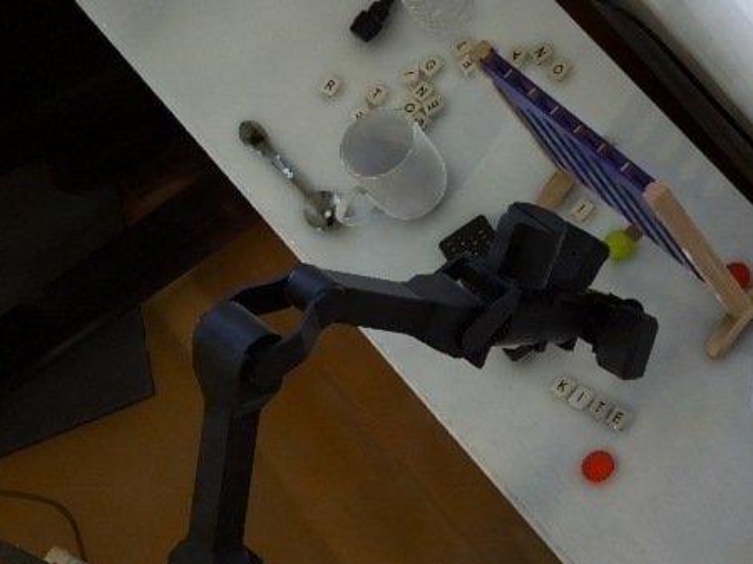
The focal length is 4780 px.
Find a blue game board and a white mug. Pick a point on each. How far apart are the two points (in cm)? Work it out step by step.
Blue game board: at (537, 111), depth ≈ 442.5 cm
White mug: at (385, 133), depth ≈ 471.0 cm
Gap across the image ≈ 13.8 cm
Depth gap = 471.0 − 442.5 = 28.5 cm
Straight-line distance = √(gap across the image² + depth gap²) = √(13.8² + 28.5²) = 31.7 cm
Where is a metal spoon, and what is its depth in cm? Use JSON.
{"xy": [323, 205], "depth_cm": 477.5}
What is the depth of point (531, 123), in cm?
454.3
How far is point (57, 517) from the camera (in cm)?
552.2
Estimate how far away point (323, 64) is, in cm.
486.4
